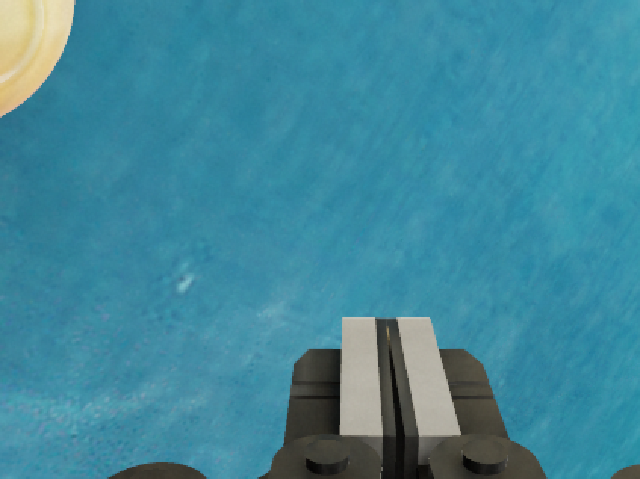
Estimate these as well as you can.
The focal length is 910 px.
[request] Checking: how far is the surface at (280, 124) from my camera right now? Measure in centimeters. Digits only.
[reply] 34.6
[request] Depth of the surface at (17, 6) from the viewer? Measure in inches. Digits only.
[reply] 8.0
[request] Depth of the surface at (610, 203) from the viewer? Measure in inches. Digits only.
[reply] 21.1
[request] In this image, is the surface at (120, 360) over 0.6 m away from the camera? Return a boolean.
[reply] False
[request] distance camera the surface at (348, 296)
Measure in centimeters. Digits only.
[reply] 41.9
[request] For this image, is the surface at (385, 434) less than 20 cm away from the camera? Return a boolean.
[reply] True
